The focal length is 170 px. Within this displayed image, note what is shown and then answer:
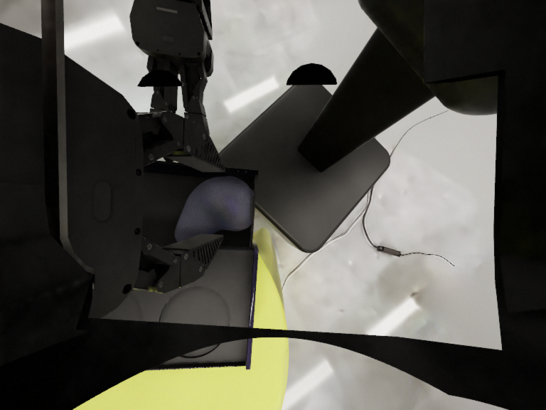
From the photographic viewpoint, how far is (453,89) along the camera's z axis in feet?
0.431

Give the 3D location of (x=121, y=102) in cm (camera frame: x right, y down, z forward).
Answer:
(-5.6, -3.8, 6.4)

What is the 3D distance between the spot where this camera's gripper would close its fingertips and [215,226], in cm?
7.2

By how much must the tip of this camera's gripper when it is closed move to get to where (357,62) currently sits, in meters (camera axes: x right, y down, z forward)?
(0.230, -0.268, 0.123)

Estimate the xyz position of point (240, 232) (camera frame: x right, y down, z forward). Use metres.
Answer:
(-0.055, 0.046, 0.294)

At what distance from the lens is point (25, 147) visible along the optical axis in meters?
0.041

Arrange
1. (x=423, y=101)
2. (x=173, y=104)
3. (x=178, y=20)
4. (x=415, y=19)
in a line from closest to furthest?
(x=415, y=19)
(x=178, y=20)
(x=173, y=104)
(x=423, y=101)

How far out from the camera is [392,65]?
0.295 meters

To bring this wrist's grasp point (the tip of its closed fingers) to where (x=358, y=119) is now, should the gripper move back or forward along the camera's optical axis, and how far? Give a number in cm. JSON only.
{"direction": "forward", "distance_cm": 21.1}

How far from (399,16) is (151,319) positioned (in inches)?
14.54

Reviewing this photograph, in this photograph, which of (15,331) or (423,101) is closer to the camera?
(15,331)

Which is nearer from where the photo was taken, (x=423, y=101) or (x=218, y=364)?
(x=218, y=364)

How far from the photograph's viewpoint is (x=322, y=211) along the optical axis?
0.731 m

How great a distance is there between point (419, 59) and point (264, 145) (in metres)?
0.622

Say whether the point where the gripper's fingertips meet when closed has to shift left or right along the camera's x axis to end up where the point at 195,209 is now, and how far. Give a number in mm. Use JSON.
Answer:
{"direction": "left", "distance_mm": 47}

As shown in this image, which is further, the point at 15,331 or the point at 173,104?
the point at 173,104

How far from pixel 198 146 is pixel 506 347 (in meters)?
0.166

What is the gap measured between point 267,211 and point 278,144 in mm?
286

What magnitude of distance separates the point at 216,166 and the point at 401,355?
0.603 feet

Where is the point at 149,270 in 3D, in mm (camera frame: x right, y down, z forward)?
(-72, 39, 102)

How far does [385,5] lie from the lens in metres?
0.126

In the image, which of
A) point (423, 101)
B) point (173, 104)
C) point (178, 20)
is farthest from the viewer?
point (423, 101)

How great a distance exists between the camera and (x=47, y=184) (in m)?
0.021

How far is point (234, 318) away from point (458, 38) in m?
0.267

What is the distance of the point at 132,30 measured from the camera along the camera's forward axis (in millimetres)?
199

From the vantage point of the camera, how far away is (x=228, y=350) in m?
0.216

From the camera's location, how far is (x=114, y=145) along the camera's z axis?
6.2cm
